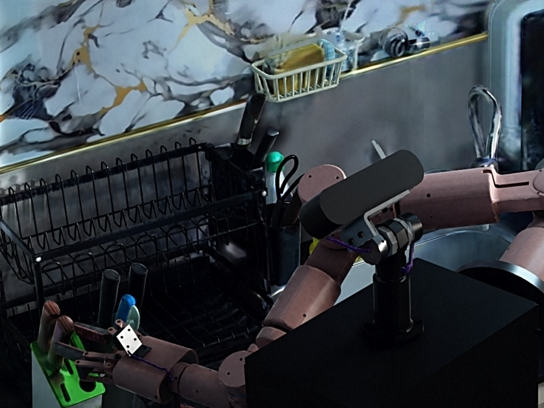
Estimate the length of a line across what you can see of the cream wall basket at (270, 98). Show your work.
True size ≈ 15.2 cm
Edges: (255, 83), (341, 69)
Apparent size = √((341 − 255)² + (83 − 69)²) = 87 px
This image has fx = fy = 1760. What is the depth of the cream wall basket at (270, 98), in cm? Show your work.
Depth = focal length × true size ÷ apparent size = 1760 × 15.2 ÷ 87 = 307.5 cm
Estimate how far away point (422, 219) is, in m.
2.255
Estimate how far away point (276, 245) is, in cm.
283.0
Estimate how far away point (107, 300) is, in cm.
254.2
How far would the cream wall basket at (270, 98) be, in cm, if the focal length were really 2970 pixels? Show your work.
Depth = focal length × true size ÷ apparent size = 2970 × 15.2 ÷ 87 = 518.9 cm
